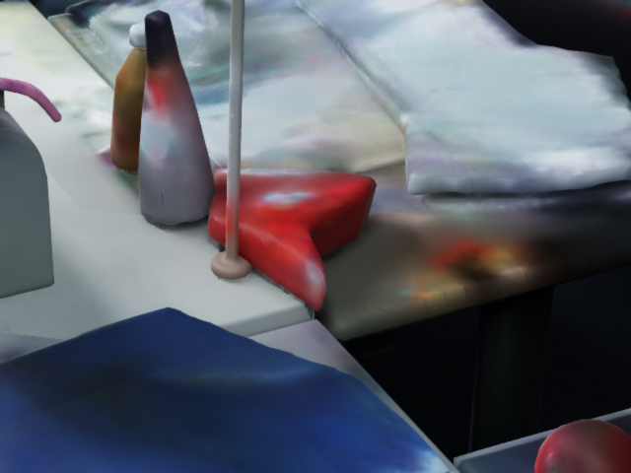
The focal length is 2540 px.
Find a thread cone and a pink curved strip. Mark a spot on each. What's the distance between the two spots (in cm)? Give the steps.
Thread cone: pixel (173, 191), depth ~ 325.8 cm
Pink curved strip: pixel (35, 93), depth ~ 311.6 cm
Gap in the image plane ~ 19.9 cm
Depth gap = 325.8 - 311.6 = 14.2 cm
Distance = sqrt(gap in the image plane**2 + depth gap**2) = sqrt(19.9**2 + 14.2**2) = 24.4 cm
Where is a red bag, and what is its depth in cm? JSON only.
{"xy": [289, 248], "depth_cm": 314.8}
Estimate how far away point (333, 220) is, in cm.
323.5
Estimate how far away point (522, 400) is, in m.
3.46
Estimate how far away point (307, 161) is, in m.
3.47
